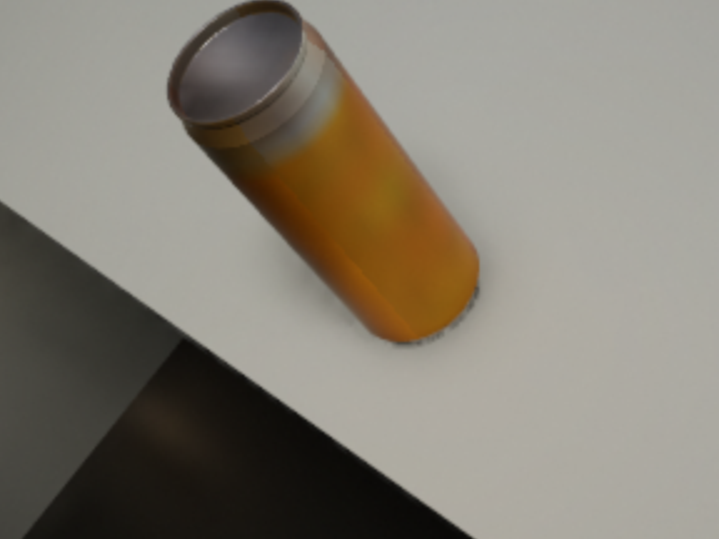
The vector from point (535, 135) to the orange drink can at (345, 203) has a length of 4.9 inches.
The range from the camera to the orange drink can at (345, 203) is 17.0 inches.
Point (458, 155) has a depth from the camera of 21.3 inches.
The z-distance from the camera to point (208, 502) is 57.4 inches.
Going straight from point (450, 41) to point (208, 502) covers 38.2 inches.
